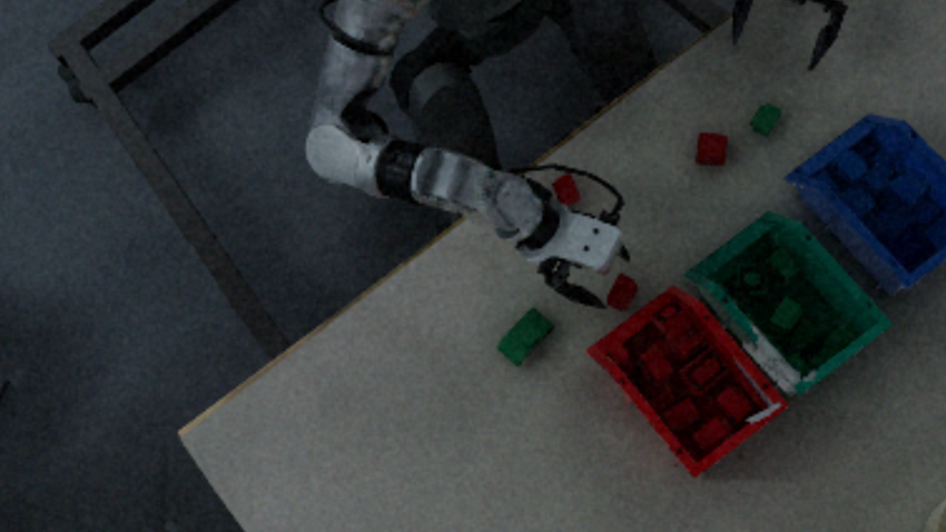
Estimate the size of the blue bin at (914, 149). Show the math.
True size ≈ 13.4 cm
Edges: (838, 240), (942, 158)
Apparent size = √((942 - 838)² + (240 - 158)²) = 132 px
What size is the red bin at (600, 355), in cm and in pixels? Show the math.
True size ≈ 17.7 cm
Edges: (632, 315), (739, 443)
Apparent size = √((739 - 632)² + (443 - 315)²) = 167 px
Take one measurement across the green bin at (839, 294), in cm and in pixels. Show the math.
True size ≈ 18.0 cm
Edges: (733, 236), (840, 364)
Apparent size = √((840 - 733)² + (364 - 236)²) = 167 px
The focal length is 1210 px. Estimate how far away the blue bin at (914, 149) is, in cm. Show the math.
Depth = focal length · true size / apparent size = 1210 · 13.4 / 132 = 122.8 cm
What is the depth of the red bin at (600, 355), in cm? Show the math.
Depth = focal length · true size / apparent size = 1210 · 17.7 / 167 = 128.2 cm
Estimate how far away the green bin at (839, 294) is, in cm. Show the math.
Depth = focal length · true size / apparent size = 1210 · 18.0 / 167 = 130.4 cm
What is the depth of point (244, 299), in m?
2.090
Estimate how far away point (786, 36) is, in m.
1.395
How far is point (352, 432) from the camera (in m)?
1.339
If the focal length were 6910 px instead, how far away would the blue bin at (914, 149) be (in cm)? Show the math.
Depth = focal length · true size / apparent size = 6910 · 13.4 / 132 = 701.5 cm
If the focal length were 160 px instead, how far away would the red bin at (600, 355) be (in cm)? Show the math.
Depth = focal length · true size / apparent size = 160 · 17.7 / 167 = 17.0 cm
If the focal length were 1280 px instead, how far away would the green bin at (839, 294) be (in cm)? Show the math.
Depth = focal length · true size / apparent size = 1280 · 18.0 / 167 = 138.0 cm
